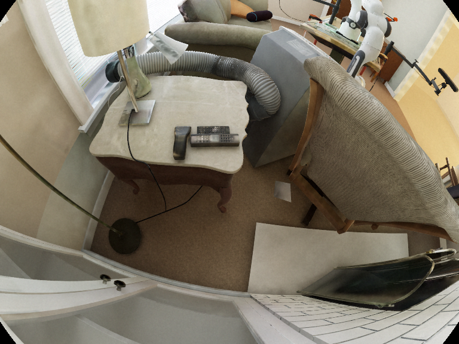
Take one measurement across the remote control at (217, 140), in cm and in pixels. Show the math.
True span ≈ 18.7 cm
Endpoints: (190, 140), (239, 140)
Span in the image = 239 - 190 = 49 px
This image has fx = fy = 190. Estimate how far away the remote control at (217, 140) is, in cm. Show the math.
Depth = focal length * true span / span in the image = 190 * 18.7 / 49 = 72.5 cm
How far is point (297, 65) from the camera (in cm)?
76.1
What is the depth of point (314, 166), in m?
0.836
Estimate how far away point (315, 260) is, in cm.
107.3
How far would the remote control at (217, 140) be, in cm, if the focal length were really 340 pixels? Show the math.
Depth = focal length * true span / span in the image = 340 * 18.7 / 49 = 129.8 cm
